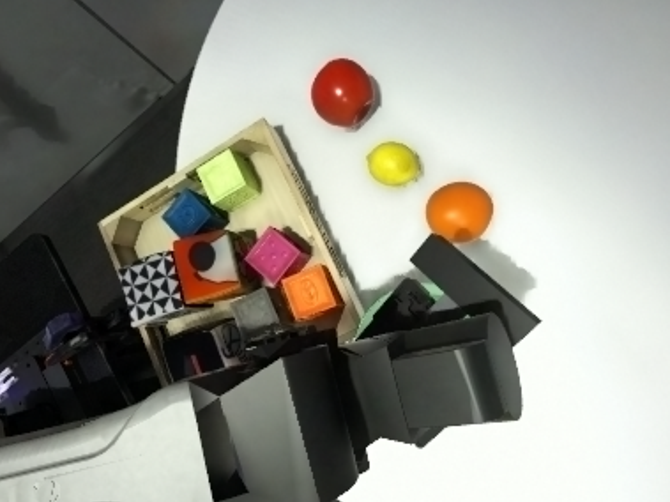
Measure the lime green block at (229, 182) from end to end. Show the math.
Real span ≈ 7.4 cm
Opposite edges: (215, 155), (241, 206)
Apparent span = √((241 − 215)² + (206 − 155)²) = 57 px
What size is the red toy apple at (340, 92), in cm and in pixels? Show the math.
Real span ≈ 7.6 cm
Opposite edges: (318, 74), (367, 113)
Apparent span = √((367 − 318)² + (113 − 74)²) = 63 px
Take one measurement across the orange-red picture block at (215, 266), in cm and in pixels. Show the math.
Real span ≈ 8.4 cm
Opposite edges: (178, 274), (245, 260)
Apparent span = √((245 − 178)² + (274 − 260)²) = 68 px
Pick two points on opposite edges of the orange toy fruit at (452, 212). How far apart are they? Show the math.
Real span ≈ 7.0 cm
Opposite edges: (426, 212), (492, 212)
Apparent span = 492 − 426 = 66 px
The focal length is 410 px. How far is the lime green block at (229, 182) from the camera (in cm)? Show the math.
Depth = focal length × real span / apparent span = 410 × 7.4 / 57 = 53.2 cm
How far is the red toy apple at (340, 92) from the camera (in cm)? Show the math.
Depth = focal length × real span / apparent span = 410 × 7.6 / 63 = 49.5 cm
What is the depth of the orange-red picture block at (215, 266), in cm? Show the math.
Depth = focal length × real span / apparent span = 410 × 8.4 / 68 = 50.6 cm
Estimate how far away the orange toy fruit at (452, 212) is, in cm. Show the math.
Depth = focal length × real span / apparent span = 410 × 7.0 / 66 = 43.5 cm
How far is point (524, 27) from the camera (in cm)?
49.6
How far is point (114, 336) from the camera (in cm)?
62.6
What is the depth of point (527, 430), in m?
0.480
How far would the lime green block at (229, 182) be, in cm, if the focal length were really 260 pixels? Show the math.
Depth = focal length × real span / apparent span = 260 × 7.4 / 57 = 33.8 cm
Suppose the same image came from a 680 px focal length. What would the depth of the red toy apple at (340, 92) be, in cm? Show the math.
Depth = focal length × real span / apparent span = 680 × 7.6 / 63 = 82.0 cm
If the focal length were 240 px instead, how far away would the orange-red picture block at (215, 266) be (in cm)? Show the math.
Depth = focal length × real span / apparent span = 240 × 8.4 / 68 = 29.6 cm
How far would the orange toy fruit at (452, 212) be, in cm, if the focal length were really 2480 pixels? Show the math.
Depth = focal length × real span / apparent span = 2480 × 7.0 / 66 = 263.0 cm
